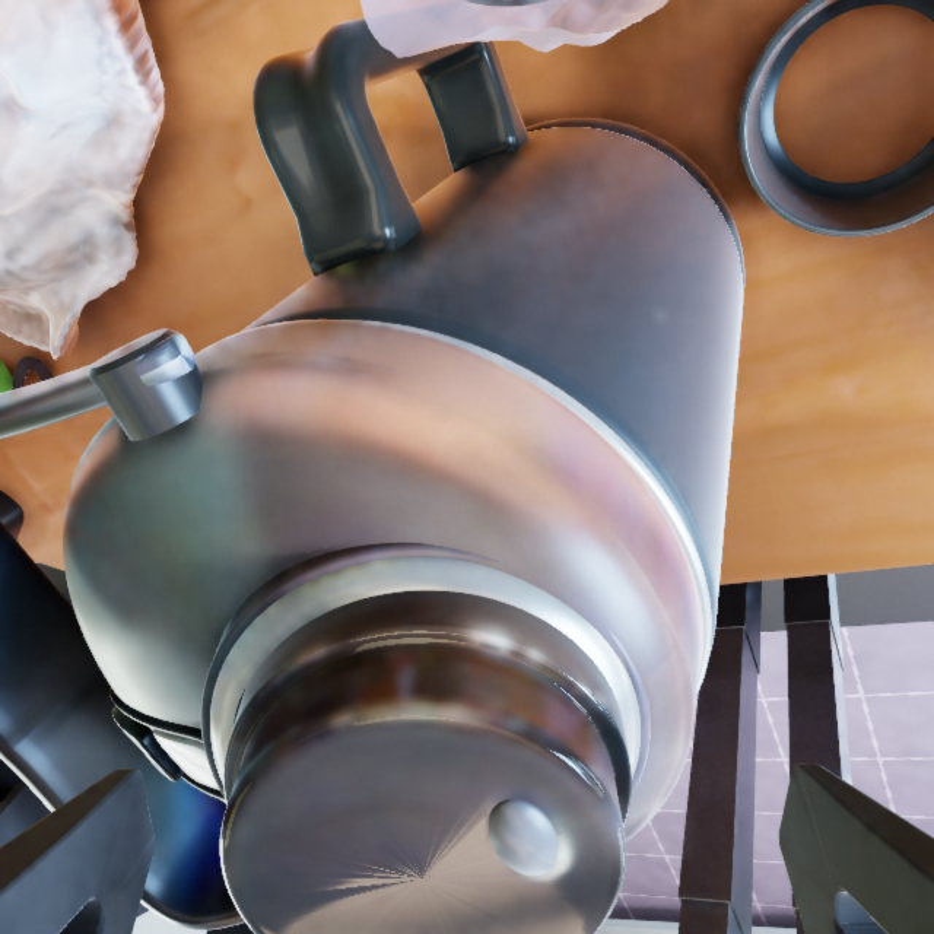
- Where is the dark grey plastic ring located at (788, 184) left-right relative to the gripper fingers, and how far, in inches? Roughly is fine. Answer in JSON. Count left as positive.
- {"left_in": -5}
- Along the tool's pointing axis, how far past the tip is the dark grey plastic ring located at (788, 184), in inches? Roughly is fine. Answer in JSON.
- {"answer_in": 8}
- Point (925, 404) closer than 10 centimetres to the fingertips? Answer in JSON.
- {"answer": false}
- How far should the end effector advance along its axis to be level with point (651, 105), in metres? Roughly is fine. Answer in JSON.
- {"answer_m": 0.23}
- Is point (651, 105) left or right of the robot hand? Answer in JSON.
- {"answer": "right"}
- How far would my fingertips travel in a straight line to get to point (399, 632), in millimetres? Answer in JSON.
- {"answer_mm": 24}
